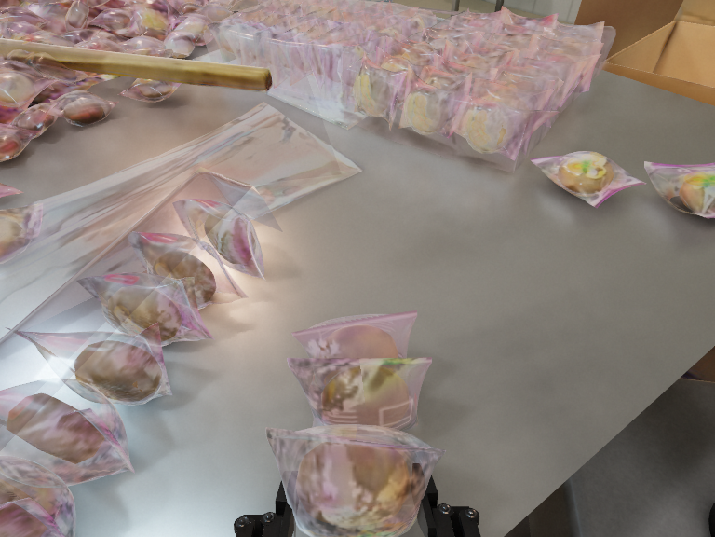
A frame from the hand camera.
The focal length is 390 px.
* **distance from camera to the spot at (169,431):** 26 cm.
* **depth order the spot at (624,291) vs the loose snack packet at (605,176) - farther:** The loose snack packet at (605,176).
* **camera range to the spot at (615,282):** 33 cm.
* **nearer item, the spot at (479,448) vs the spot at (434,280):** The spot at (479,448).
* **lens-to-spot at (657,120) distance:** 51 cm.
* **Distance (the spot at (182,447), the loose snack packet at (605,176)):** 44 cm.
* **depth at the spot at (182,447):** 25 cm.
